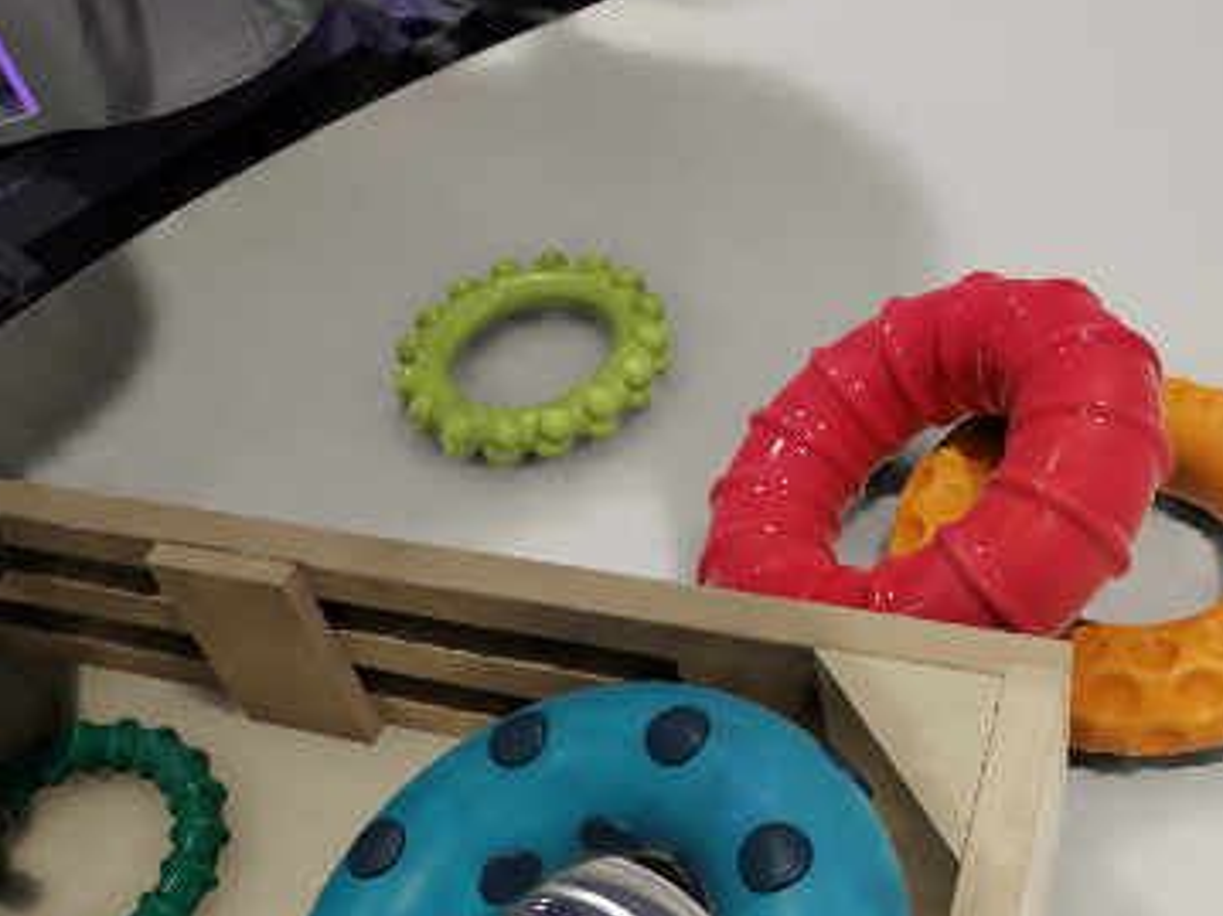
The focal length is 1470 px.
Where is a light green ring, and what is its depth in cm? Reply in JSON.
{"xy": [465, 423], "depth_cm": 33.8}
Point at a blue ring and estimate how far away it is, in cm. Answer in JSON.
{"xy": [427, 900], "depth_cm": 21.7}
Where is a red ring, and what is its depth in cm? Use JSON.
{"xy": [1050, 359], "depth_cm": 25.3}
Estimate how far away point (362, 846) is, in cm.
22.1
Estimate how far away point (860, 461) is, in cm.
29.6
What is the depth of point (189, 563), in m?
0.27
